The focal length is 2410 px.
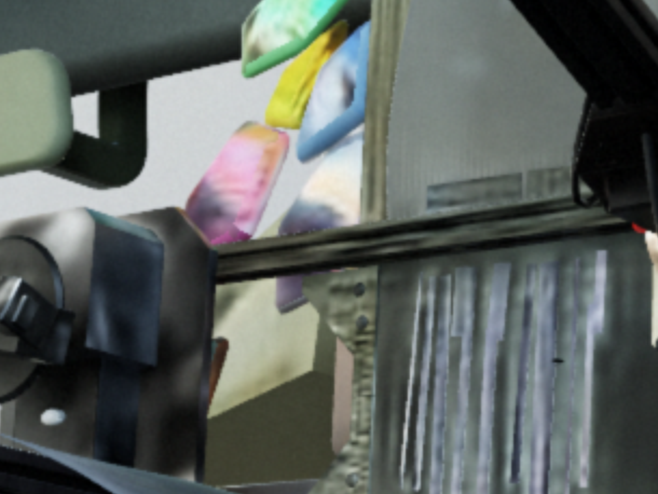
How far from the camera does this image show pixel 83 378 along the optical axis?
1420 mm

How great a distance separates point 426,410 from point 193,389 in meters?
0.154

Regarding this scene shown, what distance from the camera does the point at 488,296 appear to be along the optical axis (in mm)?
1325

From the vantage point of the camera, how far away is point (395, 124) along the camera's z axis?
139.4 cm

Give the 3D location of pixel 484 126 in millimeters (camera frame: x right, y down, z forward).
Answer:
(87, -68, 1353)

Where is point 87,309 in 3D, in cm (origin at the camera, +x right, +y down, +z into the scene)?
(-14.0, 3.6, 139.4)

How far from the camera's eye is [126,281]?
1.421 metres

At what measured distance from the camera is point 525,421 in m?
1.290

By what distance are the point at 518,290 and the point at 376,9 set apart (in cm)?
21.3

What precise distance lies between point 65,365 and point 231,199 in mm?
165

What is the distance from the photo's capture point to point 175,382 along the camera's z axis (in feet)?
4.659

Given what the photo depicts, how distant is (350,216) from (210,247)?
4.19 inches

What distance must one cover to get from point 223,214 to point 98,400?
0.564 ft

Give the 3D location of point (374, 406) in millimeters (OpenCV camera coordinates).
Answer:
(26, 90, 1357)

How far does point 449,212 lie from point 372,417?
12.5 centimetres

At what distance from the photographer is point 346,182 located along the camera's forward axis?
4.914 feet

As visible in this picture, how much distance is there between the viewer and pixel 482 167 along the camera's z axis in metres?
1.347

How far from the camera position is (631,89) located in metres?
1.012
